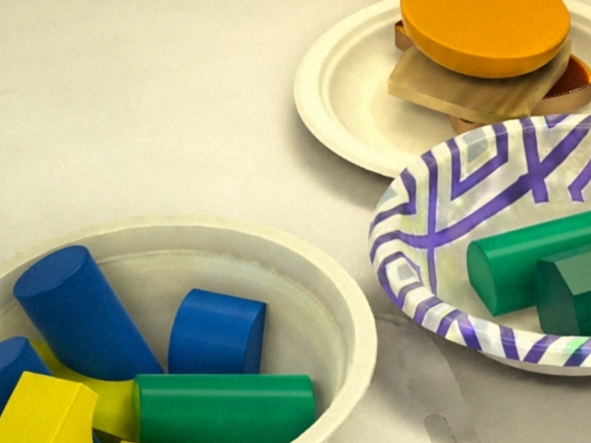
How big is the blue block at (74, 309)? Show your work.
True size ≈ 5.1 cm
Edge pixels: (42, 258), (119, 381)
Apparent size = √((119 - 42)² + (381 - 258)²) = 145 px
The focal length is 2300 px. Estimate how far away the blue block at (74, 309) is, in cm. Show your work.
Distance = focal length · true size / apparent size = 2300 · 5.1 / 145 = 80.9 cm
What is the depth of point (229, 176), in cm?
95.2
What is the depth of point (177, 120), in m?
0.986
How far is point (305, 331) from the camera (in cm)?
81.1
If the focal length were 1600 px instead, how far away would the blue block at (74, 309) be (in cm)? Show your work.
Distance = focal length · true size / apparent size = 1600 · 5.1 / 145 = 56.3 cm
